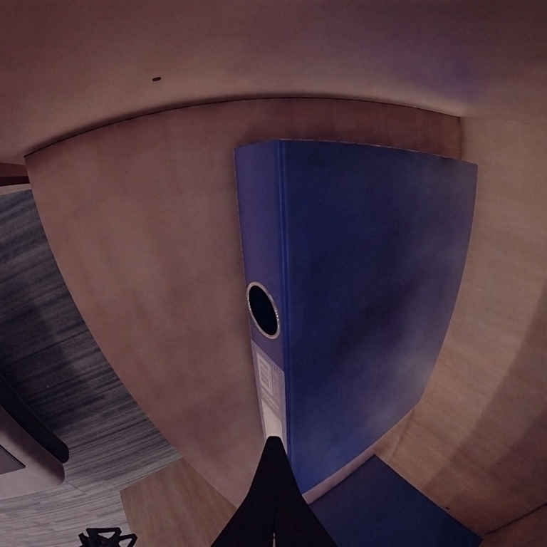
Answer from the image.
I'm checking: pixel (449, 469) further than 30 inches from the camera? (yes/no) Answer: No.
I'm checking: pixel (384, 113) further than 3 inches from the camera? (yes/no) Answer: Yes.
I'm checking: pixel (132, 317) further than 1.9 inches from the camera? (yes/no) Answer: Yes.
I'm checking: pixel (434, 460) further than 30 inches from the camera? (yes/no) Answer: No.
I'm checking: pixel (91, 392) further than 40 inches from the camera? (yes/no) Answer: No.
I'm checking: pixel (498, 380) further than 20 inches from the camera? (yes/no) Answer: No.
